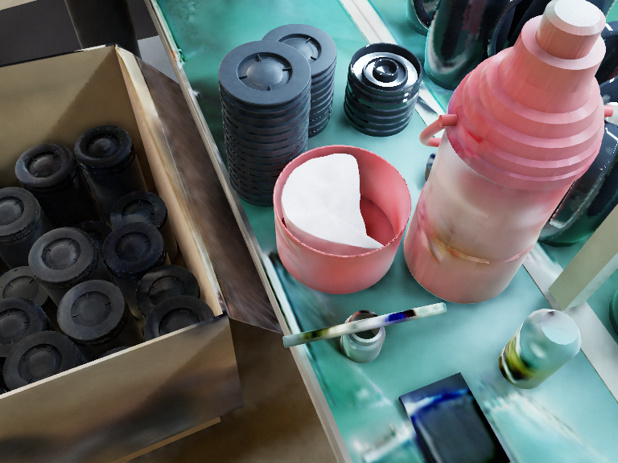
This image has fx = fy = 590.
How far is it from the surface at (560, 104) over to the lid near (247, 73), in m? I get 0.364 m.
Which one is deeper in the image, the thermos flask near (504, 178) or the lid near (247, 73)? The lid sits farther back.
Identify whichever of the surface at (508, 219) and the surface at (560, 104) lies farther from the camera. I'd go with the surface at (508, 219).
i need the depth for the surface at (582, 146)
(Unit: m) Roughly 0.552 m.
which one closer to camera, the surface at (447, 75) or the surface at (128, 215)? The surface at (447, 75) sits closer.
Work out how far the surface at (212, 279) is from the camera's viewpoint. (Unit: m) 0.838 m or so.
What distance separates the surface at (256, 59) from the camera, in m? It's 0.738 m away.
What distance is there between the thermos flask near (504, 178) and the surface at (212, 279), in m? About 0.437 m, straight-line.
